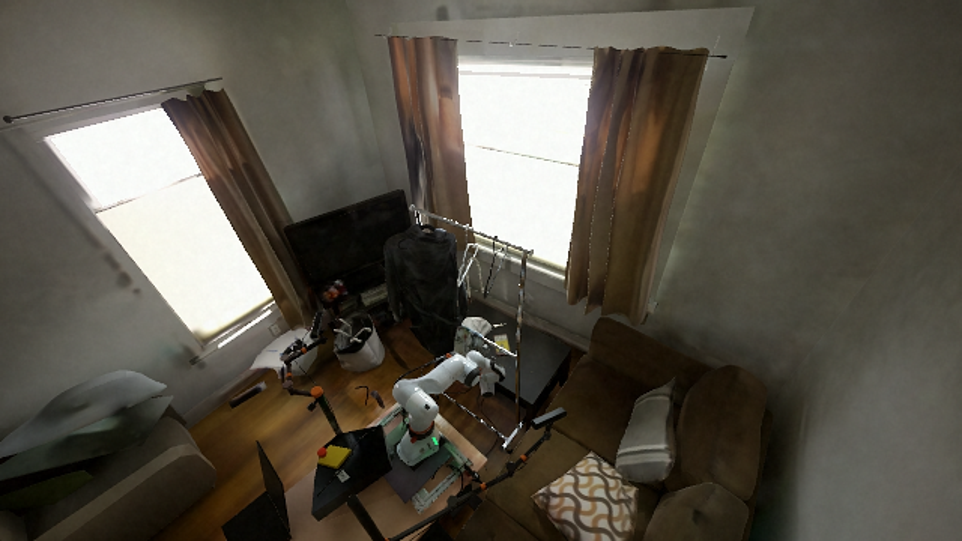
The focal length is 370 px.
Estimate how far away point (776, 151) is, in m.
1.720
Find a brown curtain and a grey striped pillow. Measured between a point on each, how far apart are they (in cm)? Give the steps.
Brown curtain: at (659, 93), depth ≈ 168.2 cm
Grey striped pillow: at (647, 450), depth ≈ 193.8 cm
Offset across the image ≈ 175.7 cm
Depth offset = 193.8 − 168.2 = 25.6 cm
Distance = √(offset across the image² + depth offset²) = √(175.7² + 25.6²) = 177.6 cm
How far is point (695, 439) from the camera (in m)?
1.819
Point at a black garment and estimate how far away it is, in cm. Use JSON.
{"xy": [429, 256], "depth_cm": 213.8}
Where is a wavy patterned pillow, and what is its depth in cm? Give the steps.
Location: (582, 495)
Opposite edges: (562, 534), (627, 480)
Size in pixels = √((627 − 562)² + (534 − 480)²) = 85 px
True size ≈ 39.8 cm
Depth = focal length × true size / size in pixels = 370 × 39.8 / 85 = 173.2 cm
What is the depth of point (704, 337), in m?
2.471
